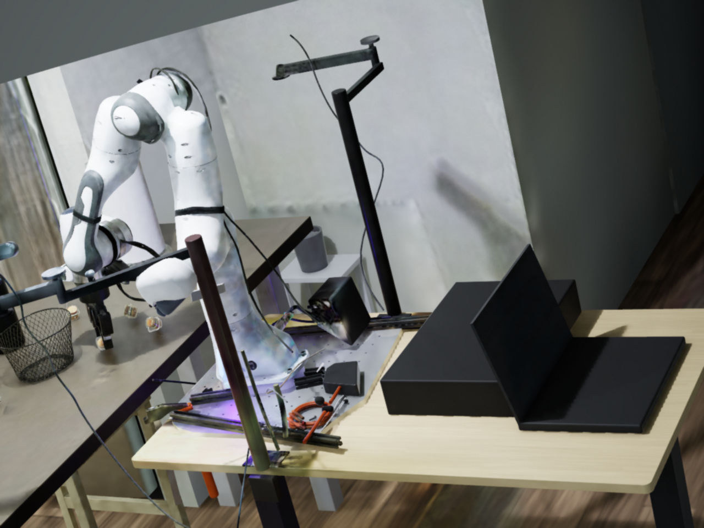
sensor-to-power brick at x=331, y=381 distance:
3.5 m
the point at x=388, y=294–the laptop at x=613, y=373 distance:
0.7 m
the laptop at x=613, y=373 z distance from camera:
3.3 m
farther object (the orange cord at x=327, y=406 | the point at x=297, y=253):
the point at x=297, y=253
